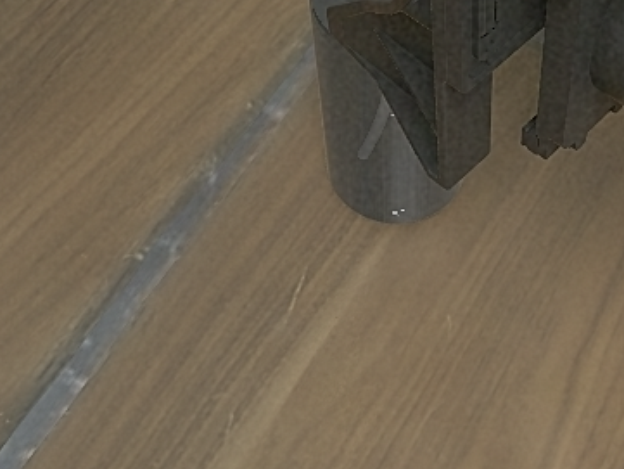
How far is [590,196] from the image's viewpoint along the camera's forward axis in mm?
462

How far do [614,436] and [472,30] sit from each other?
23.5cm

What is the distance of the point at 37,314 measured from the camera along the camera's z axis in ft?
1.489

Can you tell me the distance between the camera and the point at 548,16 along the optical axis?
24.3 centimetres

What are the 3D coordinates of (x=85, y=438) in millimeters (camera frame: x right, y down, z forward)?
(-93, 86, 424)

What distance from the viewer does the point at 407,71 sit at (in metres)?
0.294

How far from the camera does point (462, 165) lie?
0.294 meters

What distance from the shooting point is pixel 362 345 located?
43.4 centimetres

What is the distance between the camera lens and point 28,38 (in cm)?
53.1

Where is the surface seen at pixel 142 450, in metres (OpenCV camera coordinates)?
(-0.069, 0.091, 0.420)

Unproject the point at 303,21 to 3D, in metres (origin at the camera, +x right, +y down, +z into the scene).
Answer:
(-0.003, -0.116, 0.525)

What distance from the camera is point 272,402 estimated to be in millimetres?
425

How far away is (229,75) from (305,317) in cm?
14.5

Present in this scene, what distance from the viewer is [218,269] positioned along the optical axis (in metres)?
0.458

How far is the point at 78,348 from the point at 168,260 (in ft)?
0.182
